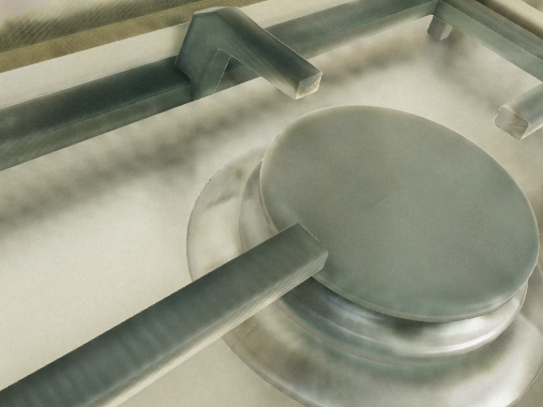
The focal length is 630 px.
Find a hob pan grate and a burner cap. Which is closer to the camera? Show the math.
Hob pan grate: at (84, 108), depth ~ 17.9 cm
Burner cap: at (383, 239), depth ~ 15.3 cm
Depths: 15.3 < 17.9
Answer: burner cap
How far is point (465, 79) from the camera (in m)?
0.27
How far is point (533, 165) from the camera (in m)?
0.23
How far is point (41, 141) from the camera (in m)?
0.17
